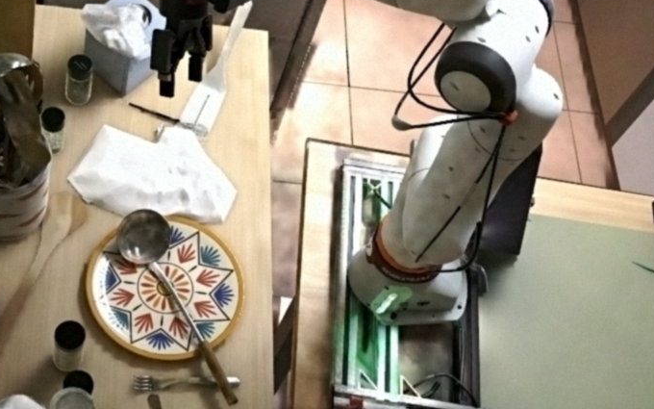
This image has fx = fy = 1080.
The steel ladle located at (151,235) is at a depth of six feet.
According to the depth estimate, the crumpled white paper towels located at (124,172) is six feet from the camera.
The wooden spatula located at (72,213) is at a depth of six feet.
